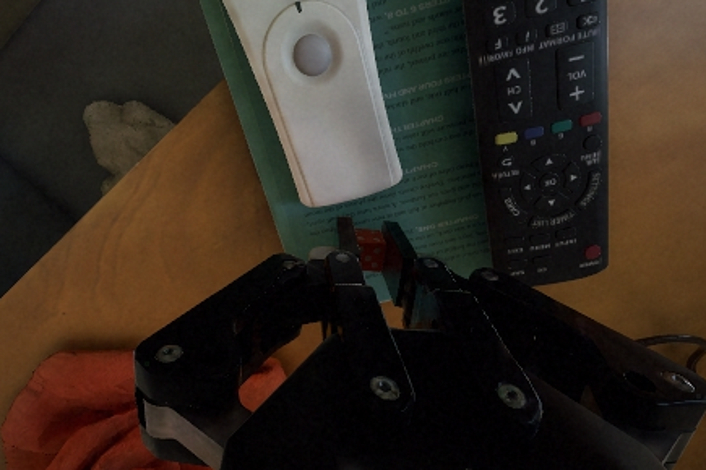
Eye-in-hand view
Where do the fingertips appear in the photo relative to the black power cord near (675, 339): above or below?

above

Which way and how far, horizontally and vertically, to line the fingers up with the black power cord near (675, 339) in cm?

right by 17.8cm; down by 6.8cm

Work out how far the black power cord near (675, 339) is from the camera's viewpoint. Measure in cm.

approx. 20.2cm

